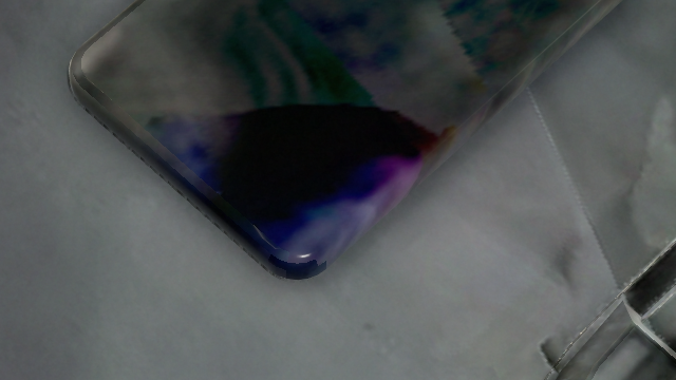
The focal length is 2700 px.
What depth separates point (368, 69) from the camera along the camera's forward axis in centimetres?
60.5

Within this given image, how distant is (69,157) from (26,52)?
0.030 m

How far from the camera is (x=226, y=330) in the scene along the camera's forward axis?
0.585m

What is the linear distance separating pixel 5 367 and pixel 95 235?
3.7cm

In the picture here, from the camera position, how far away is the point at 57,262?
0.592 metres

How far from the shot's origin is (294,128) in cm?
59.8

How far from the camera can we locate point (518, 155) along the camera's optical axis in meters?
0.606

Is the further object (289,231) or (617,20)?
(617,20)

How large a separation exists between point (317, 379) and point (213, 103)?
68 mm

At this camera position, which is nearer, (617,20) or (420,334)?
(420,334)

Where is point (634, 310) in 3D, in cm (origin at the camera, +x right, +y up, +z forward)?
(6.4, -2.6, 58.6)

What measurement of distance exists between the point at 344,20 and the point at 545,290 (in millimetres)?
78

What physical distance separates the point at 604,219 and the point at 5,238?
0.133 meters

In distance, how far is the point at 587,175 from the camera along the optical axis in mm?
603

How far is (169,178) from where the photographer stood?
0.598 meters

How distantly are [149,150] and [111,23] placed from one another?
0.111 feet

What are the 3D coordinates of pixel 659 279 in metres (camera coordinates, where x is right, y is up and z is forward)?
(0.070, -0.020, 0.590)

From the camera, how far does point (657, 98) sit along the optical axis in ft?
2.012

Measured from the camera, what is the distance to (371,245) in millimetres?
595

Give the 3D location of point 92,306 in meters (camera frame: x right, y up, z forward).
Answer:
(-0.054, -0.025, 0.587)
